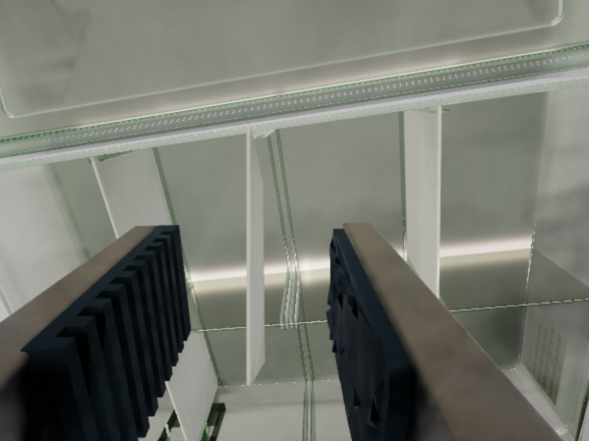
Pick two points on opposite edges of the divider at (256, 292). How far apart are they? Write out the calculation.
Actual span ≈ 6.2 cm
Edges: (256, 151), (256, 375)
Span in pixels = 375 - 151 = 224 px
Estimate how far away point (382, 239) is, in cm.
6.3
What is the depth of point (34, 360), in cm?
3.5
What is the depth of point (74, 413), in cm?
3.7
